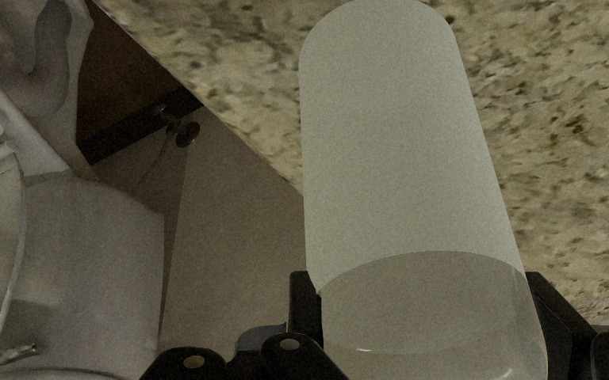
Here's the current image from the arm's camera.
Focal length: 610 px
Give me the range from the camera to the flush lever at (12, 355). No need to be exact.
around 74cm

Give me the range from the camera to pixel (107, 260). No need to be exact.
around 86cm

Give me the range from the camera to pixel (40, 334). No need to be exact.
around 76cm

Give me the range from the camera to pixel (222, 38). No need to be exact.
around 26cm

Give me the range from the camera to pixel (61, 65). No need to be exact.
around 108cm

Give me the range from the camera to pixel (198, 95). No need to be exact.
around 29cm

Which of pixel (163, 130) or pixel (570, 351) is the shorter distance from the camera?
pixel (570, 351)

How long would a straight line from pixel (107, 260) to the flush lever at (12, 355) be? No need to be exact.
around 18cm

